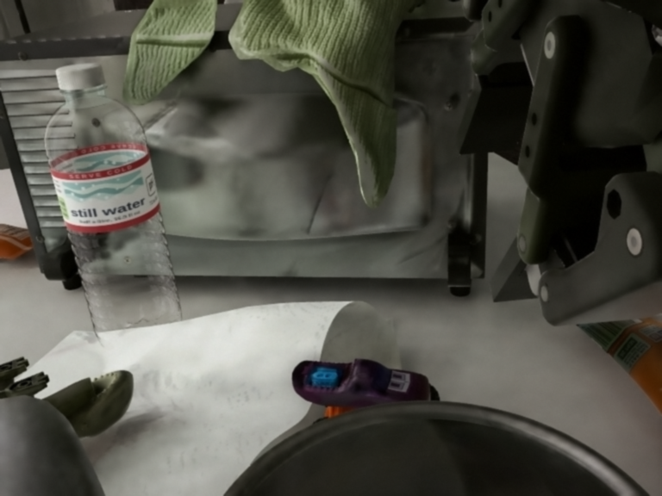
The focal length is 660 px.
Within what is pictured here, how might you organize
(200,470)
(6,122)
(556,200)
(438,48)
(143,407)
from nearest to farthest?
(556,200) → (200,470) → (143,407) → (438,48) → (6,122)

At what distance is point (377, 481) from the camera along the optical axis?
280mm

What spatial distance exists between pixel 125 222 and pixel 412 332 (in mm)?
208

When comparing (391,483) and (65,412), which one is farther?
(65,412)

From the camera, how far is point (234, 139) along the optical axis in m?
0.439

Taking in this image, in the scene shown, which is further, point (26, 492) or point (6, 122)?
point (6, 122)

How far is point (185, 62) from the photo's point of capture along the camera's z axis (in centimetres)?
42.7

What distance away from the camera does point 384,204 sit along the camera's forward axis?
0.455 m

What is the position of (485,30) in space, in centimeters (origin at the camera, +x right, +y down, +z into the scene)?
(4.4, -6.2, 18.8)

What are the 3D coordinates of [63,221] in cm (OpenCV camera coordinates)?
(-21.0, -2.1, 51.9)

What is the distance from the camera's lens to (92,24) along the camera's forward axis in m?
0.537

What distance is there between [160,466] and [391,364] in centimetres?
15.5

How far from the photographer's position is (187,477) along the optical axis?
31.7 cm

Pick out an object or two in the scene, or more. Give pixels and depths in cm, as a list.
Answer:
- green towel (363, 83): 37.4 cm

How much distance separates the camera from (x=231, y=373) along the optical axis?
39.6 cm

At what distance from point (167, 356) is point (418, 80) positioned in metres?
0.241

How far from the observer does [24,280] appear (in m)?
0.588

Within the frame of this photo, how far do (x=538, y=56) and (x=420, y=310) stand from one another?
1.108ft
